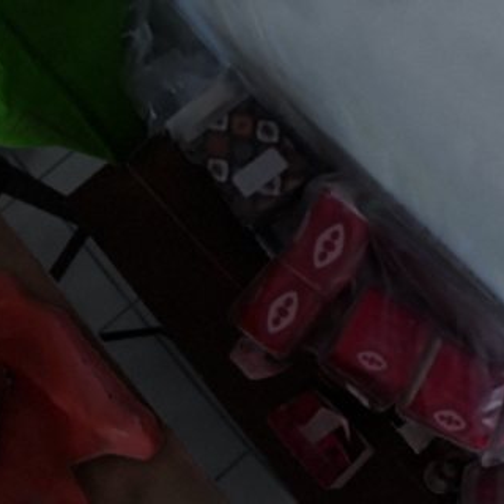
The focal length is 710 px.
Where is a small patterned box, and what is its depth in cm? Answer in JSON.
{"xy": [259, 177], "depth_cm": 96.8}
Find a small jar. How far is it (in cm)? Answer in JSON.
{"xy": [437, 481], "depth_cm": 89.3}
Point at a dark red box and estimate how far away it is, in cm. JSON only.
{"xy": [331, 459], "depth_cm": 82.9}
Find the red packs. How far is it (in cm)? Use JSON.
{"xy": [473, 375], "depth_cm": 80.9}
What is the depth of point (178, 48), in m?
1.09
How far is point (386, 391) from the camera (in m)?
0.83
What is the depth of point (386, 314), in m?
0.85
